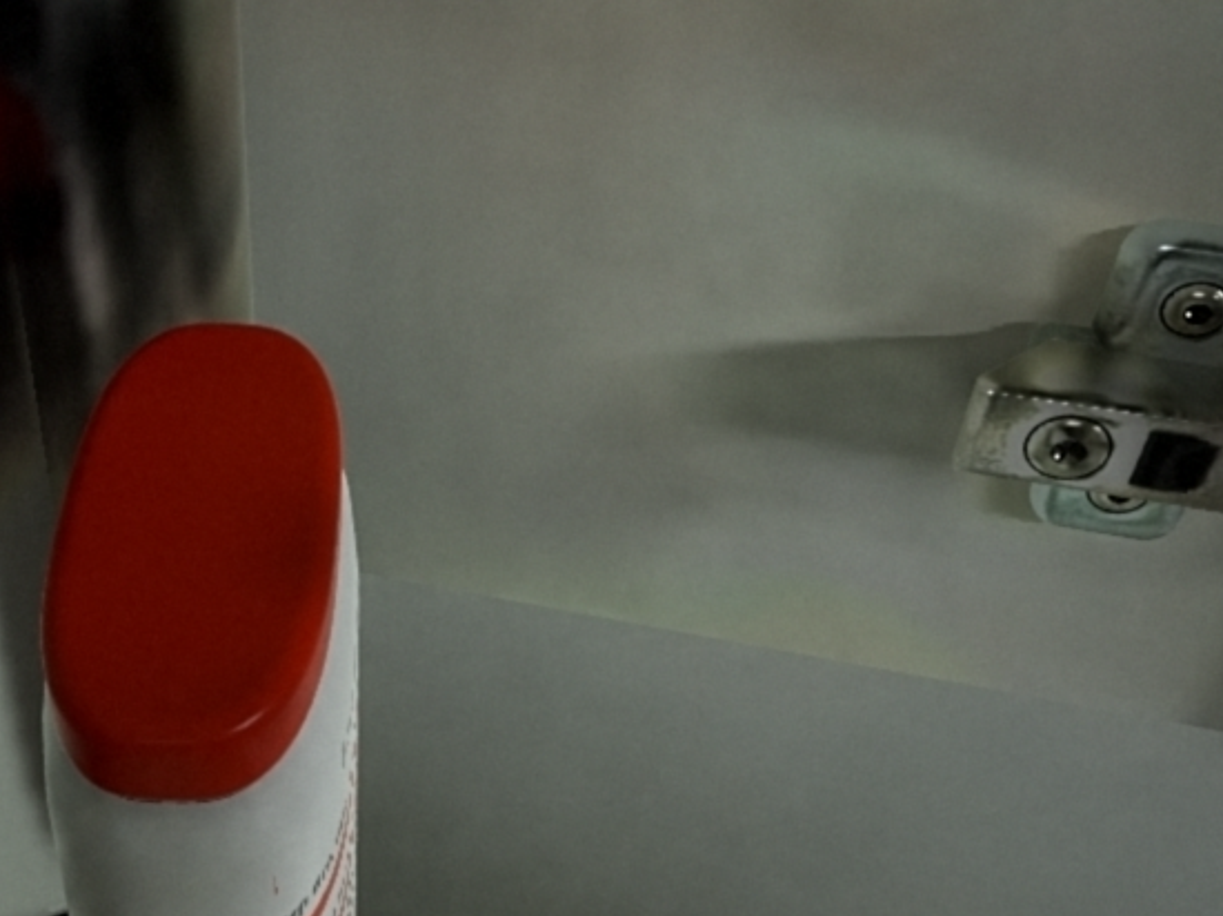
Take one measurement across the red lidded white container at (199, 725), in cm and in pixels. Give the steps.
Actual size ≈ 2.5 cm
Edges: (42, 725), (358, 725)
Size in pixels = 358 − 42 = 316 px
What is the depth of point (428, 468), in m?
0.27
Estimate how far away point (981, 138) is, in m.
0.21
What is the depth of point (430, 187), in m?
0.23
